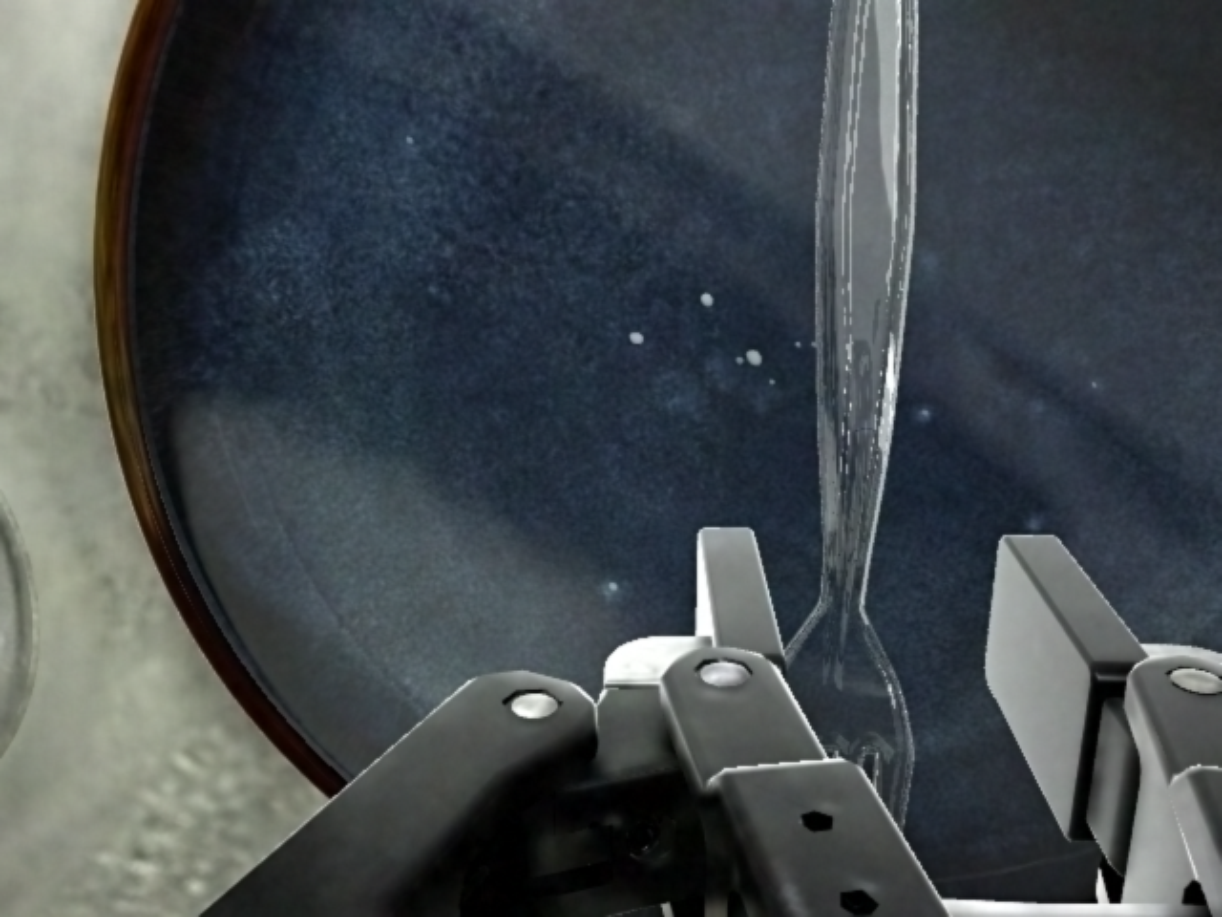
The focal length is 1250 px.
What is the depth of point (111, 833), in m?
0.246
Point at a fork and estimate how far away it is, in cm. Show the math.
Location: (860, 491)
Opposite edges: (849, 563), (858, 431)
Size in pixels = sqrt((858 - 849)^2 + (563 - 431)^2) = 132 px
True size: about 2.1 cm
Distance from the camera = focal length * true size / size in pixels = 1250 * 2.1 / 132 = 19.9 cm
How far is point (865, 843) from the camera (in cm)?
8.9
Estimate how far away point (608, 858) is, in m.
0.118
